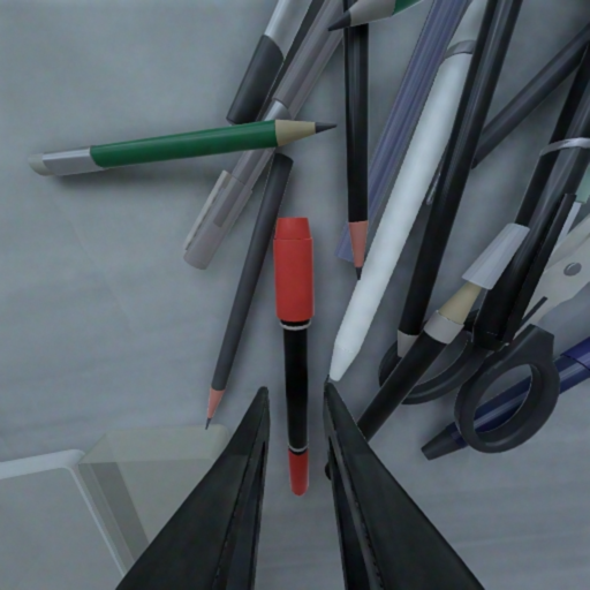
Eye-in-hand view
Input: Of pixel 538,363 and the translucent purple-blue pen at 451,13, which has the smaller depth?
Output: The translucent purple-blue pen at 451,13.
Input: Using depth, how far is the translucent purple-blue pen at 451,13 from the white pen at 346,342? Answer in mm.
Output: 106 millimetres.
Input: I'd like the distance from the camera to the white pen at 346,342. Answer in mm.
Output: 89 millimetres.
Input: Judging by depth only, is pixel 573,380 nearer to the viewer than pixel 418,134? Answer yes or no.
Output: No.
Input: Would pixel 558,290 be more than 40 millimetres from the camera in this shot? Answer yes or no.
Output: Yes.
